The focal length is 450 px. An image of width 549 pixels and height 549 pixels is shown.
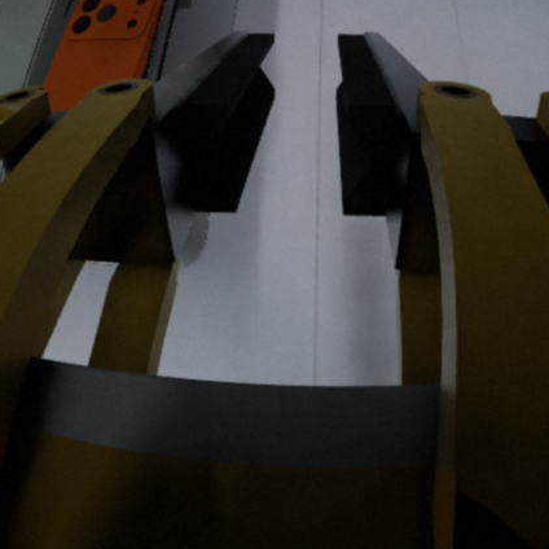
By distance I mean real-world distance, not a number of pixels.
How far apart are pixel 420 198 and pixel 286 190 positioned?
0.197m

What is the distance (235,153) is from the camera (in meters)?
0.084

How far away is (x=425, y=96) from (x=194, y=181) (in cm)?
4.2

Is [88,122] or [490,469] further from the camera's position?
[88,122]

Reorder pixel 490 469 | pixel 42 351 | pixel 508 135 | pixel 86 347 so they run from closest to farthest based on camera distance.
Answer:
pixel 490 469 → pixel 508 135 → pixel 42 351 → pixel 86 347

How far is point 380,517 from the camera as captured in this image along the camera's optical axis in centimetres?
1.8

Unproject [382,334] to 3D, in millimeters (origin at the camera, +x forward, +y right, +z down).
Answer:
(235, 57, 33)

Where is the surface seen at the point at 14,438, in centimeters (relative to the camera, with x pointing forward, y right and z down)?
(2.2, -1.5, 1.0)

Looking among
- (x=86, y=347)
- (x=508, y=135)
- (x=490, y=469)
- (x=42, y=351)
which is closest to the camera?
(x=490, y=469)

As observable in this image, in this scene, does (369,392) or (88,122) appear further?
(88,122)

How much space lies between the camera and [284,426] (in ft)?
0.075

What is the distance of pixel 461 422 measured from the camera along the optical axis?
1.7 centimetres

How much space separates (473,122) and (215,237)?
8.58 inches

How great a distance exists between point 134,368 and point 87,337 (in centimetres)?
22.8

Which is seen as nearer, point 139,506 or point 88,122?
point 139,506

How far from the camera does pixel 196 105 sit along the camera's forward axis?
0.067 meters

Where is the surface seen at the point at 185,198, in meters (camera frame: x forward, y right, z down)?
(0.073, -0.015, -0.012)

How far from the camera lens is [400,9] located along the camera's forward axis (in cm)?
25.2

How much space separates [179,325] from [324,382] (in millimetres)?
85

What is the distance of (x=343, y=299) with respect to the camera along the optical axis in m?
0.240

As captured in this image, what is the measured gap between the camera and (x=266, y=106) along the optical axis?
113 millimetres

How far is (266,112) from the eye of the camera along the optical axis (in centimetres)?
11.1

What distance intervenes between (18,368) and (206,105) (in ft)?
0.175
